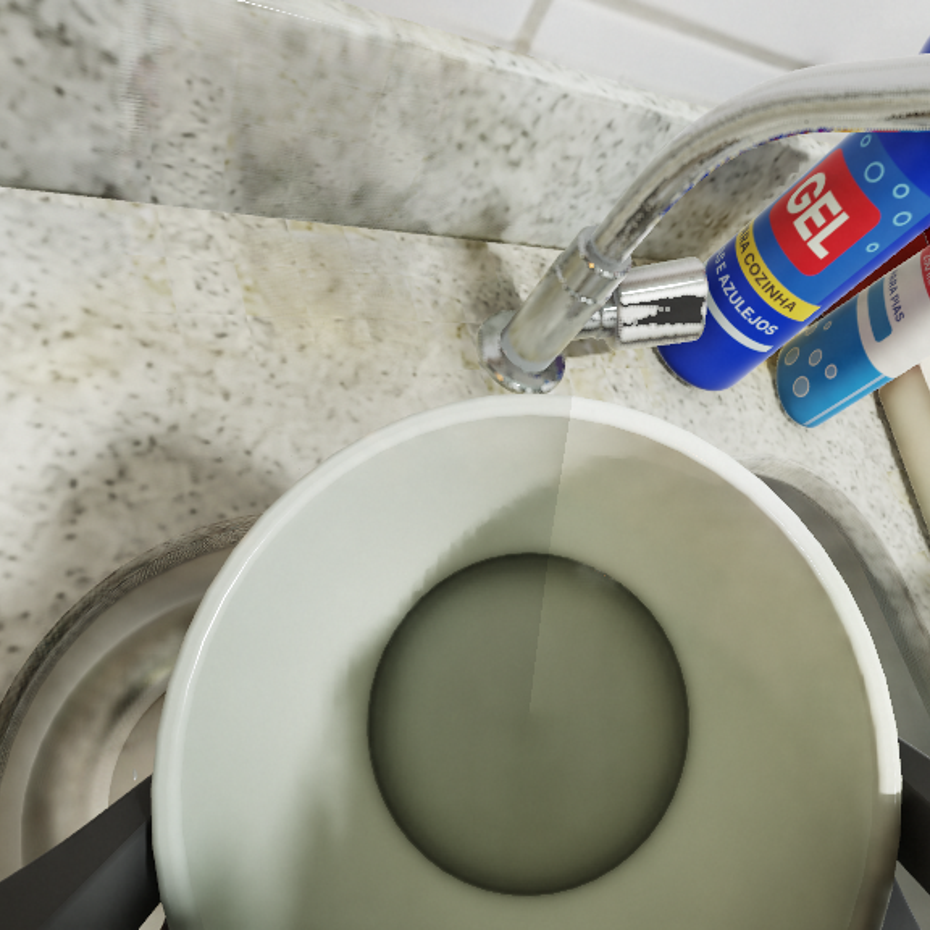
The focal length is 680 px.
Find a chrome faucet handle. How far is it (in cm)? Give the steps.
Pixel: (675, 293)
Endpoints: (649, 264), (660, 345)
Size in the image = sqrt((660 - 649)^2 + (345 - 264)^2) = 82 px
Actual size: about 3.7 cm
Depth = focal length * actual size / size in the image = 680 * 3.7 / 82 = 30.7 cm
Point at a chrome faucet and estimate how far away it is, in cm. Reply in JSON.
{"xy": [538, 338], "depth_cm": 30.7}
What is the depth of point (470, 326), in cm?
33.1
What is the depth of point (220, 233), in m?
0.287
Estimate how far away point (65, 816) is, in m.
0.289
